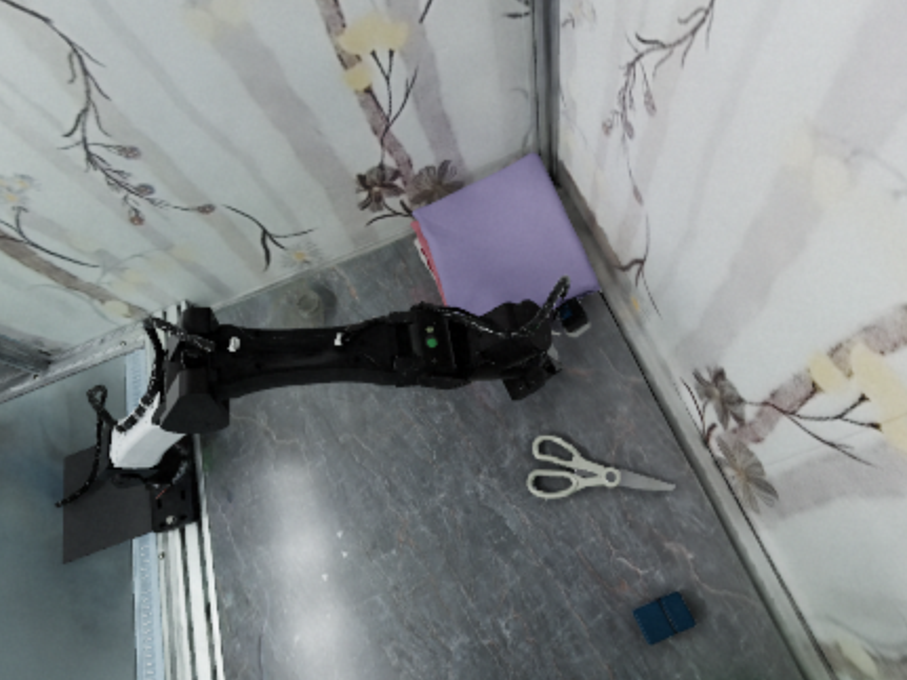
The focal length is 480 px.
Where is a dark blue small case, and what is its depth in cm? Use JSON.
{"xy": [668, 613], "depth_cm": 57.9}
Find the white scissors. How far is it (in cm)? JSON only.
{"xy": [592, 470], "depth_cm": 66.2}
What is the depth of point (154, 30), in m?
0.533
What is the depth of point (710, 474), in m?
0.661
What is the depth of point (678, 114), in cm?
47.7
